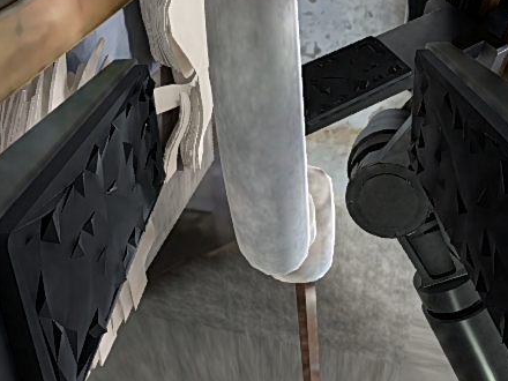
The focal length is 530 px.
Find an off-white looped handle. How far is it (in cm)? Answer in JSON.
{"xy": [270, 191], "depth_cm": 9.0}
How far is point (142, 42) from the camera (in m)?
0.46
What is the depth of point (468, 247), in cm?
6.7
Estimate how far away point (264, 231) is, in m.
0.10
